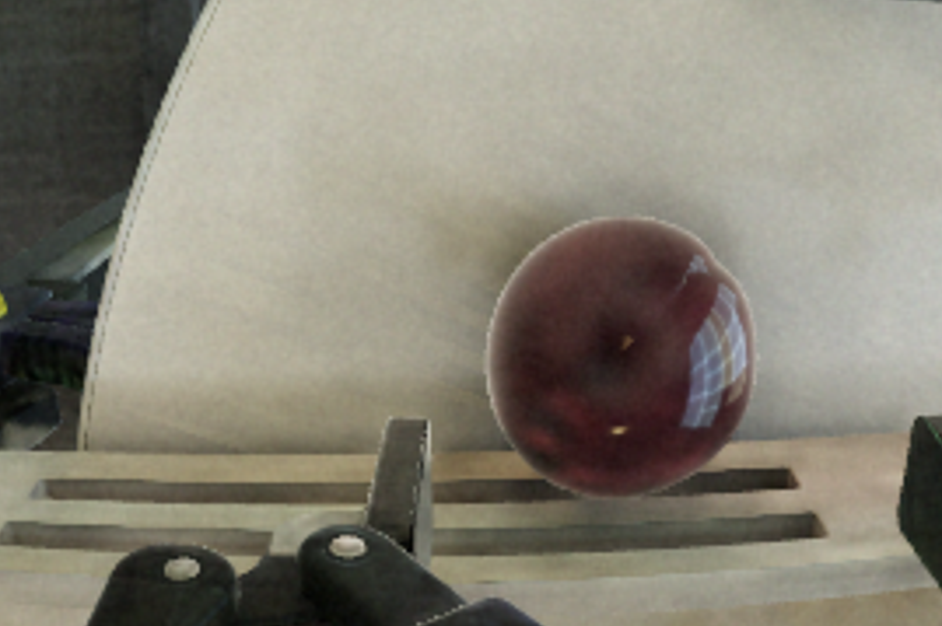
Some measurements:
The dark red round fruit @ (x=597, y=302) has a depth from the camera of 7.0 inches.
A grasp on the dark red round fruit @ (x=597, y=302) requires a jaw opening of about 2.0 inches.
